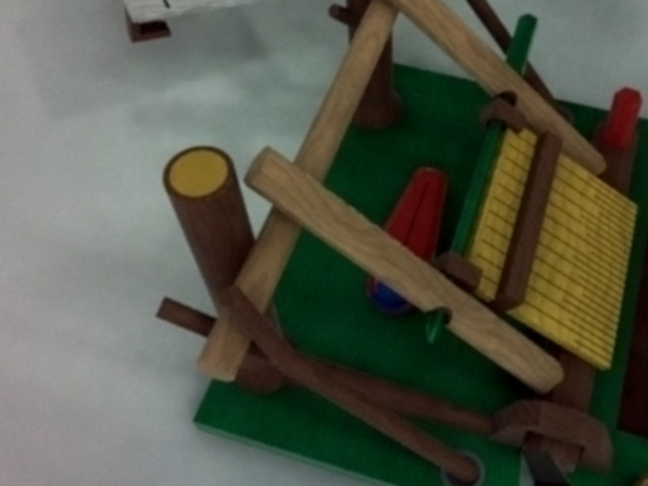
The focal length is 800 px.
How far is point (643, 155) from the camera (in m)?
0.461
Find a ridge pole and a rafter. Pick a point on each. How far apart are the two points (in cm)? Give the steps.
Ridge pole: pixel (368, 32), depth ~ 35.5 cm
Rafter: pixel (499, 80), depth ~ 38.6 cm
Difference across the image ~ 6.4 cm
Depth difference = 38.6 - 35.5 = 3.1 cm
Total distance = sqrt(difference across the image**2 + depth difference**2) = sqrt(6.4**2 + 3.1**2) = 7.1 cm
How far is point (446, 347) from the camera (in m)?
0.395
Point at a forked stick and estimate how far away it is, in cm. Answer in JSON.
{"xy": [379, 417], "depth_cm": 32.2}
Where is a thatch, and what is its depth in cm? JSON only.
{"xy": [569, 236], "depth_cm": 38.1}
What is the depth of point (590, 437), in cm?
33.9
